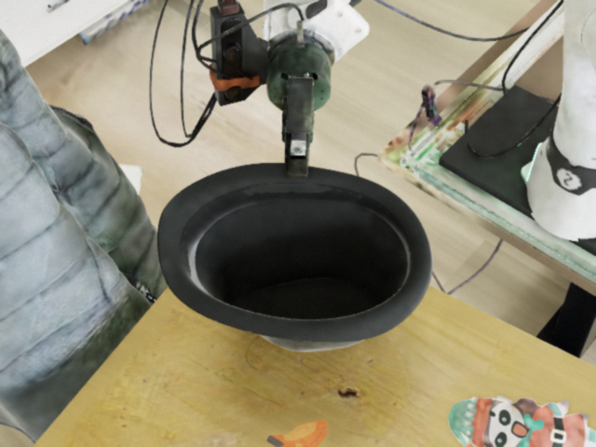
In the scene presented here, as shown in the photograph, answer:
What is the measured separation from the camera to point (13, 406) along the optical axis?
990 mm

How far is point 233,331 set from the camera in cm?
95.6

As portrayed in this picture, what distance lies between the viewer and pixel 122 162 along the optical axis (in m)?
2.378

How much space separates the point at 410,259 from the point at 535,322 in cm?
123.4

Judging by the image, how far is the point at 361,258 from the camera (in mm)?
934

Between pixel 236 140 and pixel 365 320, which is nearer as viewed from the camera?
pixel 365 320

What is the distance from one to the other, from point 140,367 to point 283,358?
6.33 inches

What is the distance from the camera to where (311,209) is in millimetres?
906

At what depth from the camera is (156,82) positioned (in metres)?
2.567

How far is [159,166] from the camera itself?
7.743 feet

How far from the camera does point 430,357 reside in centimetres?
91.8

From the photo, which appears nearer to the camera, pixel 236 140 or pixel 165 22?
pixel 236 140

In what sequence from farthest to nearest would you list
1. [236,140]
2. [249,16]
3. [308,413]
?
[249,16]
[236,140]
[308,413]

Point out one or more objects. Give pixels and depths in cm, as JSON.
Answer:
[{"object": "black hat", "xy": [361, 258], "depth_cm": 93.4}]

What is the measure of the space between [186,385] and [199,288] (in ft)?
0.495

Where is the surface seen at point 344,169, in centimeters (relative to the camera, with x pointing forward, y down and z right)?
(230.5, -14.7, 12.6)

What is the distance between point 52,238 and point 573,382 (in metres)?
0.575

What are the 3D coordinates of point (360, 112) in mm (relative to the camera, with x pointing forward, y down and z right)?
(2432, -322, 182)
